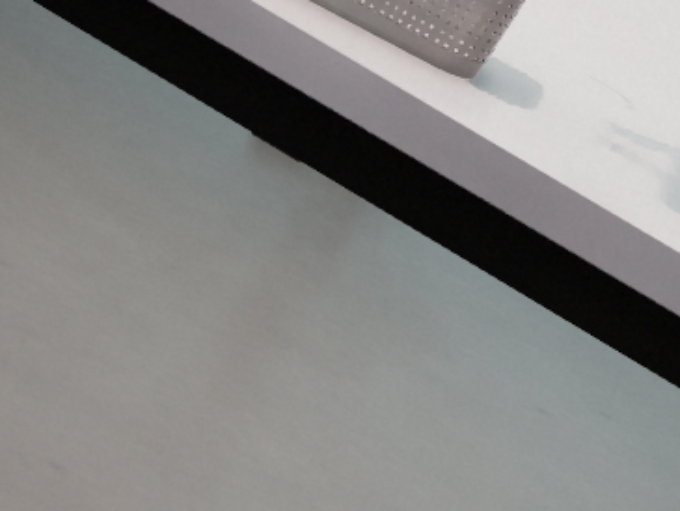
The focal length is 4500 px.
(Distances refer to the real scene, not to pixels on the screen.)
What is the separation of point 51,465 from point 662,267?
1923 mm

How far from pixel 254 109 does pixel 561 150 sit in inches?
5.79

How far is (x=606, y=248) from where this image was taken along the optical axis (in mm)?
2009

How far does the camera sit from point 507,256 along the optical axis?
6.801ft

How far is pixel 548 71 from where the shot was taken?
225.3 cm

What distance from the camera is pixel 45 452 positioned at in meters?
3.900

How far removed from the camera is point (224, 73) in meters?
2.116

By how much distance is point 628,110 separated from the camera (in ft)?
7.412

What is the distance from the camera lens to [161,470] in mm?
4009

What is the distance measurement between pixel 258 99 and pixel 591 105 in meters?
0.198

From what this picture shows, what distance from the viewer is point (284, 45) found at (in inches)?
80.96

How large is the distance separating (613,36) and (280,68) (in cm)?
42.8

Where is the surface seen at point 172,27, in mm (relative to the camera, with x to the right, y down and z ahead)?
(-79, -107, 2124)

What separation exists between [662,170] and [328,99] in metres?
0.193

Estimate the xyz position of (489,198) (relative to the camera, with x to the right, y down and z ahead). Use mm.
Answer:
(67, -26, 2027)

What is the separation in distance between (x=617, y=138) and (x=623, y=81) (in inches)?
6.29

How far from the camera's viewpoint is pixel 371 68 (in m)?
2.048

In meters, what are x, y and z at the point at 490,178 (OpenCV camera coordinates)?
(0.068, -0.035, 2.026)
